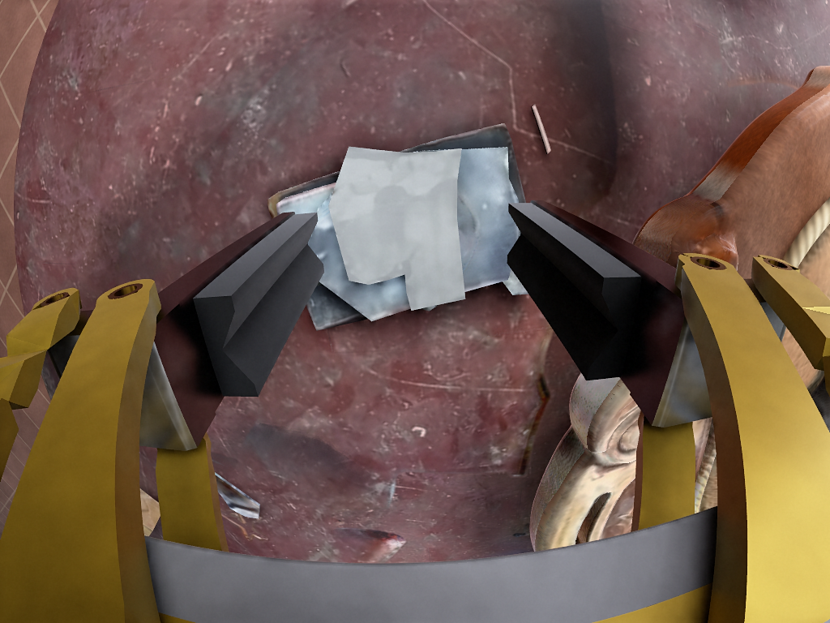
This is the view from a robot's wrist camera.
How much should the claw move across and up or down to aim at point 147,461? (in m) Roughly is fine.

0.21 to the left, 0.18 down

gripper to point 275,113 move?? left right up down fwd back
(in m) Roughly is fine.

0.06 to the left, 0.05 up, 0.06 forward

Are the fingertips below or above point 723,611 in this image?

above

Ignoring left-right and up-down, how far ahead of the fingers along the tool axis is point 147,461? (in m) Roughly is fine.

0.05

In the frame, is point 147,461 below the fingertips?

yes

